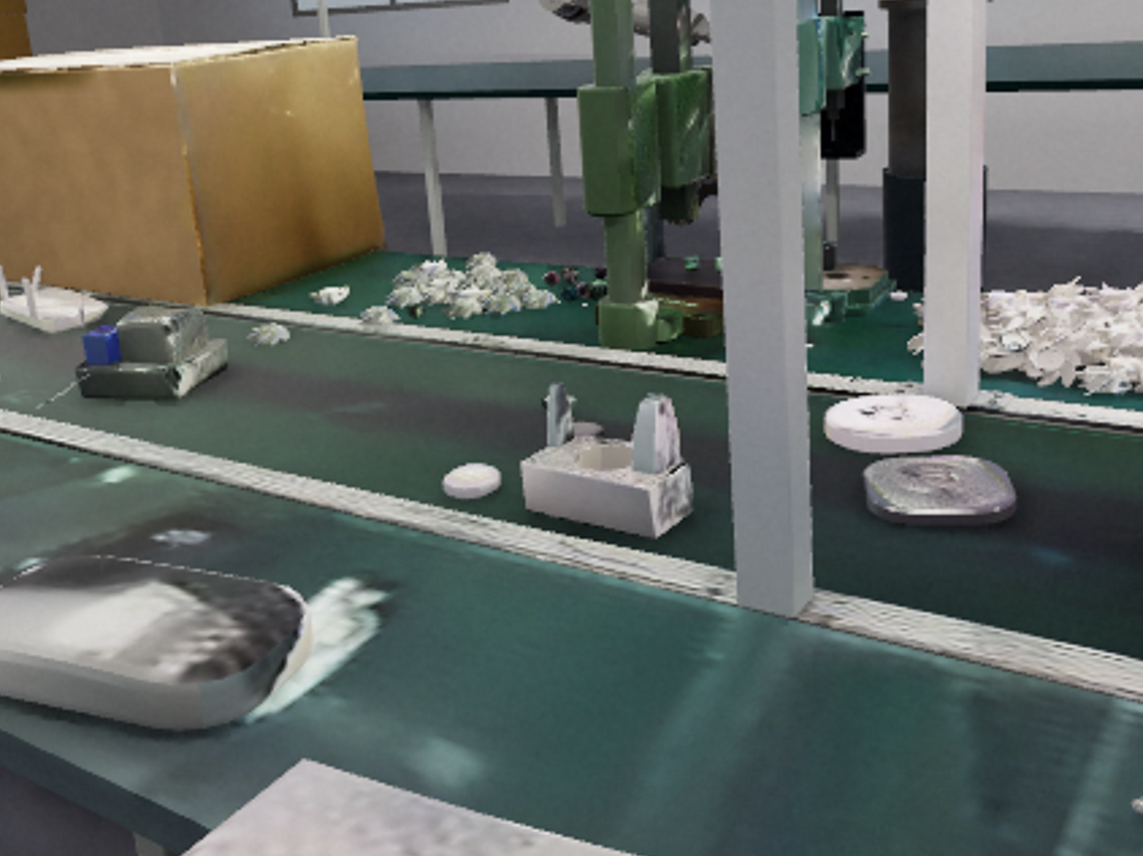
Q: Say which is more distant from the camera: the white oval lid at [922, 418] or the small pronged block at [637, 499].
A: white oval lid
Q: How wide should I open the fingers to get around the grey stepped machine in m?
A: 0.11
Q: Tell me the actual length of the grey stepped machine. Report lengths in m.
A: 0.16
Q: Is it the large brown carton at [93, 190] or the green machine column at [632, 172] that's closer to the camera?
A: green machine column
